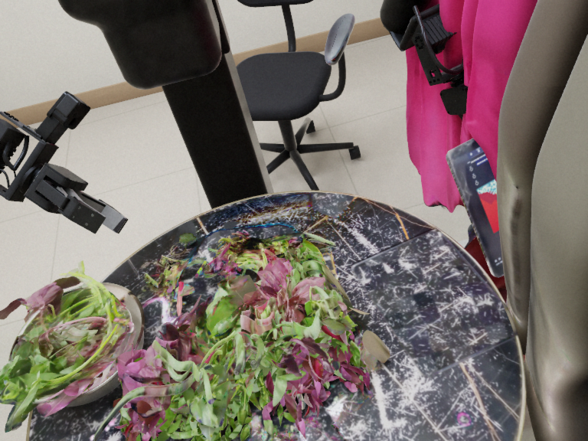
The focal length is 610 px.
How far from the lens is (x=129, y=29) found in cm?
99.5

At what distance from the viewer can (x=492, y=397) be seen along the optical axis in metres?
0.86

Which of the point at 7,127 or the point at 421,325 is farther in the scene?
the point at 421,325

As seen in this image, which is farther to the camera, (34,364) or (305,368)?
(34,364)

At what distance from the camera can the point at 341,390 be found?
35.88 inches

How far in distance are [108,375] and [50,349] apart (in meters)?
0.10

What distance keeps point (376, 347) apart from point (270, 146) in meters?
1.62

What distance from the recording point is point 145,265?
1183mm

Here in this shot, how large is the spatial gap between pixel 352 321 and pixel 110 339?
0.39 m

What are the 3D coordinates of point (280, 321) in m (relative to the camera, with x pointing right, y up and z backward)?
(-0.020, -0.155, -0.935)

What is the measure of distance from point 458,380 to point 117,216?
0.56 m

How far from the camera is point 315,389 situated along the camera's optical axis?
0.89m

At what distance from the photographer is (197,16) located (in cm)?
100.3

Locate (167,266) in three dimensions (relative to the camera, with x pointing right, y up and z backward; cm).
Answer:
(-23.8, -8.5, -115.1)

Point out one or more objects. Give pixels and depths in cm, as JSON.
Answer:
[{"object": "office chair", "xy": [276, 76], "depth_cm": 219.1}, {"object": "salad greens", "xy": [85, 347], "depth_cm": 101.4}]

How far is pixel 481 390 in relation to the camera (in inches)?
34.14

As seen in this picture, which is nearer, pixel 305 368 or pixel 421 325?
pixel 305 368

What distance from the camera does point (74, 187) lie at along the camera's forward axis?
868 mm
